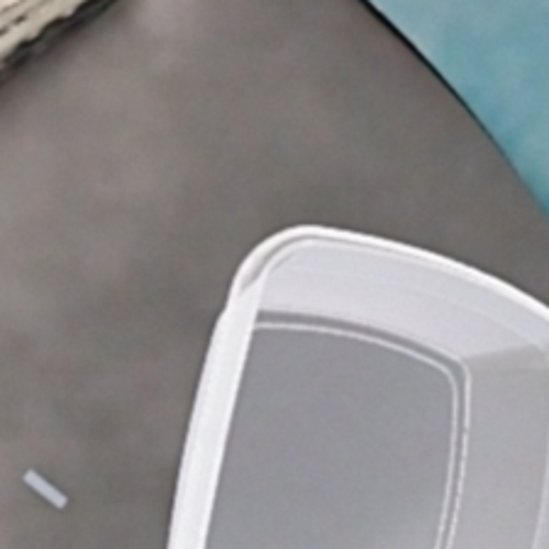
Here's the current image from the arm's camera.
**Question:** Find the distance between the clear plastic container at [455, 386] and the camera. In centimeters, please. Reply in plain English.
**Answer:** The clear plastic container at [455, 386] has a depth from the camera of 21.7 cm.

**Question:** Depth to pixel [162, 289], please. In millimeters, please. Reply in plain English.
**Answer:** The camera sees pixel [162, 289] at a depth of 183 mm.

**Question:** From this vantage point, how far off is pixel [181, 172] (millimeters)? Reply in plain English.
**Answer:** Looking through the camera, pixel [181, 172] is about 198 mm away.

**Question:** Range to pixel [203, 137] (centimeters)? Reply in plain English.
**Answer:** Looking through the camera, pixel [203, 137] is about 20.6 cm away.

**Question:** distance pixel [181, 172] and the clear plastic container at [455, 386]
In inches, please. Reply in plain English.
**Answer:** The distance separating pixel [181, 172] and the clear plastic container at [455, 386] is roughly 6.4 in.

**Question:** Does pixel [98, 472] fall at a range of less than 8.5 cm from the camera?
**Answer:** no

